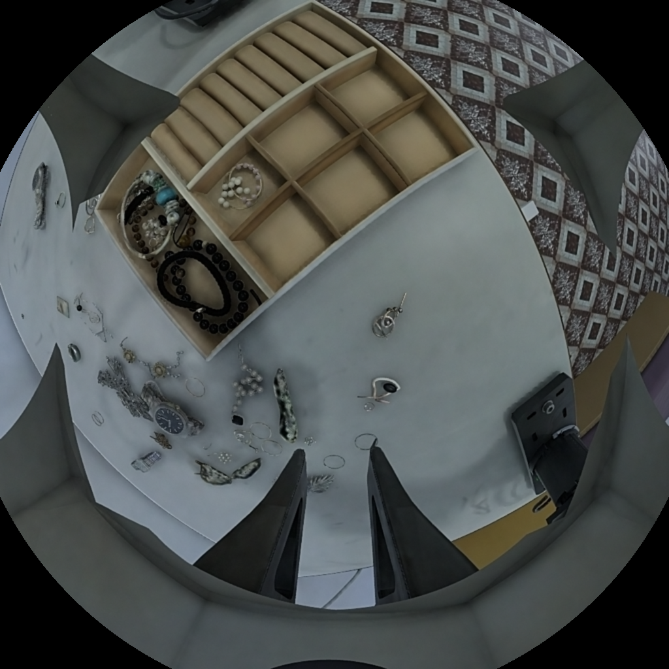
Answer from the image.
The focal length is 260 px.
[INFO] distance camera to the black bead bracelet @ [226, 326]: 15.9 cm.
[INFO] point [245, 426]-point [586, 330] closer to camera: Point [245, 426].
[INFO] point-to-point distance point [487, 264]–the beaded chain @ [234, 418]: 22.5 cm.
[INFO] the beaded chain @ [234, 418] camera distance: 19.7 cm.
